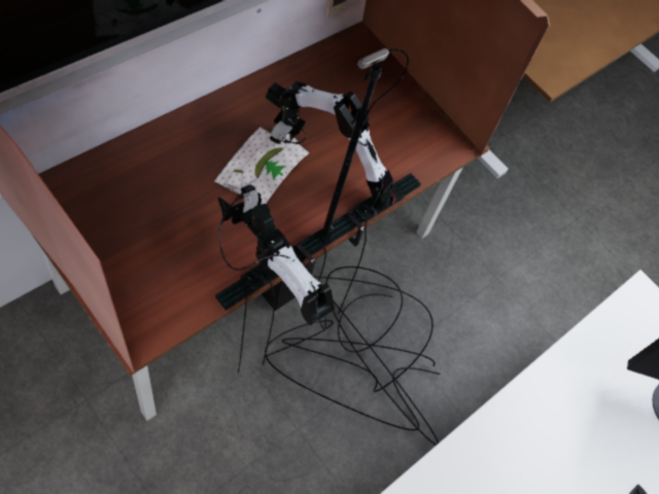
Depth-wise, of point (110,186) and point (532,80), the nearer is point (110,186).
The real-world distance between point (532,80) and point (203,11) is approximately 1.47 m.
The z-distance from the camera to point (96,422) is 3.01 m.
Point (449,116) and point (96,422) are 1.87 m apart.
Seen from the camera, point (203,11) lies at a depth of 2.63 m.
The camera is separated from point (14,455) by 2.91 m.
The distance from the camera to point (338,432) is 3.13 m.
